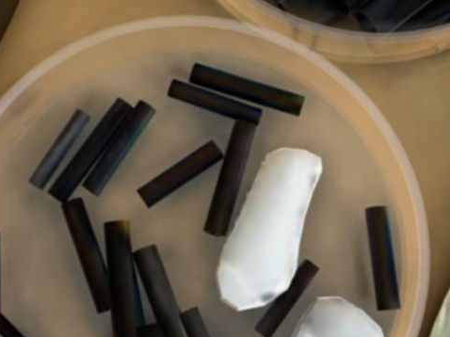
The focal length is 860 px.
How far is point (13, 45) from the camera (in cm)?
18.8
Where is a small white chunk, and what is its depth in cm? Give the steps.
Pixel: (269, 251)
Endpoints: (244, 309), (292, 148)
Apparent size = sqrt((292 - 244)**2 + (309 - 148)**2) = 168 px
Actual size ~ 3.3 cm
Distance from the camera = focal length * actual size / apparent size = 860 * 3.3 / 168 = 16.9 cm
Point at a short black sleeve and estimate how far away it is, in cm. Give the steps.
Pixel: (390, 294)
Endpoints: (375, 206), (389, 309)
Apparent size = sqrt((389 - 375)**2 + (309 - 206)**2) = 104 px
Actual size ~ 2.0 cm
Distance from the camera = focal length * actual size / apparent size = 860 * 2.0 / 104 = 16.5 cm
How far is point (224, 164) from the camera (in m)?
0.175
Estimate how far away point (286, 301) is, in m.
0.169
